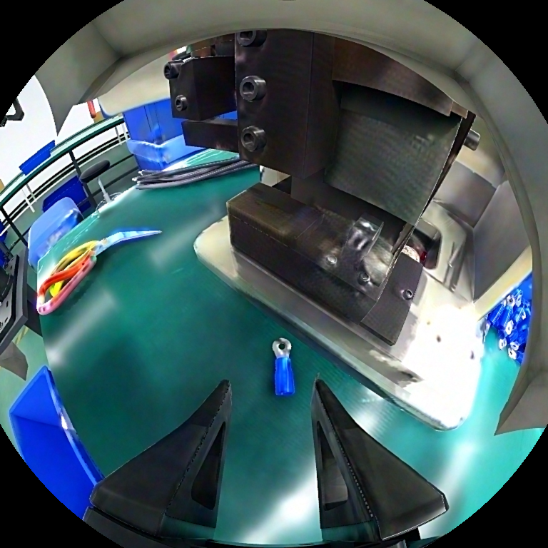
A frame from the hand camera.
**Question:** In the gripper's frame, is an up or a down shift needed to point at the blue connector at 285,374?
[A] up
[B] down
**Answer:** B

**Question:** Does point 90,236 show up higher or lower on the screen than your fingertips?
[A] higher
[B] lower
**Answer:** A

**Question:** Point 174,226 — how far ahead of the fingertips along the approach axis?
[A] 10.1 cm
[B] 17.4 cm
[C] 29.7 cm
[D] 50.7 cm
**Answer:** B

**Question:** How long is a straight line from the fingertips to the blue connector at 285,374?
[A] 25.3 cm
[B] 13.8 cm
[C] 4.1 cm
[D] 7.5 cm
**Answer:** C

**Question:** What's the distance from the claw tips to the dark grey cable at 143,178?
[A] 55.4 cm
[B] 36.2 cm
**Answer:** B

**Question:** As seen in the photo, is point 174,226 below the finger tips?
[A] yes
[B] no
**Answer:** B

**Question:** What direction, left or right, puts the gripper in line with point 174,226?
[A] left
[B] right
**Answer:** A

